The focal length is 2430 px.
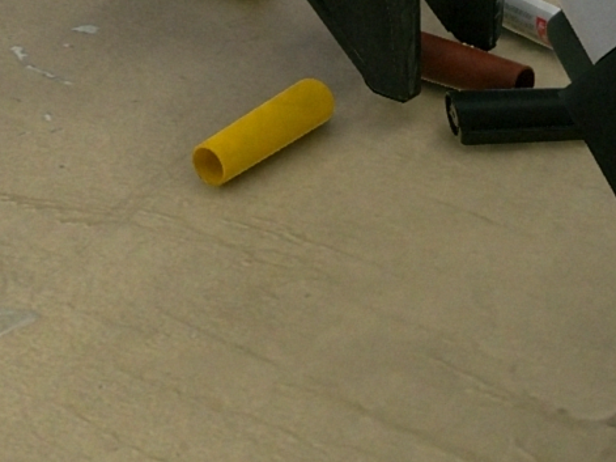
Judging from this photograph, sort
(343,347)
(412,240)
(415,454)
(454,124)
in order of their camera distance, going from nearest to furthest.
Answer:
(415,454) → (343,347) → (412,240) → (454,124)

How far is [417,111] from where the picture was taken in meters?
0.618

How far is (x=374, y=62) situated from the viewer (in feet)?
1.988

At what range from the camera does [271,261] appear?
1.826 feet

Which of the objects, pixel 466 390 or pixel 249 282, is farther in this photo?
pixel 249 282

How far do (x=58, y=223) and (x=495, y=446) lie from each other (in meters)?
0.137

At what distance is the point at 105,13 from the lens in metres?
0.678

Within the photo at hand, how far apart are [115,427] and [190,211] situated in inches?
3.56

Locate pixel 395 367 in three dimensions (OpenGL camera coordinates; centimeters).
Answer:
(1.9, -2.9, -51.6)

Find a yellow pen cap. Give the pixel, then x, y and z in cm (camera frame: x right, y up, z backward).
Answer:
(237, 155), at (-1.7, 1.8, -58.5)

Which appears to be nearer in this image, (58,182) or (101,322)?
(101,322)

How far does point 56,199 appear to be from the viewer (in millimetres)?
586

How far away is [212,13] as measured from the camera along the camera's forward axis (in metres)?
0.675

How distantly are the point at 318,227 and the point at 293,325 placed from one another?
0.043m

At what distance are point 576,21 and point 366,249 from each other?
219 mm

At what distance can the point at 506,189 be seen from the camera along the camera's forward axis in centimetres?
58.2

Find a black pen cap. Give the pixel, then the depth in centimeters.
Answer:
[510, 126], 59.8 centimeters

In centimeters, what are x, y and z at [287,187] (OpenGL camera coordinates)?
(-0.5, 1.0, -58.6)

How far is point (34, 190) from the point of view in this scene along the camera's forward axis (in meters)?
0.590
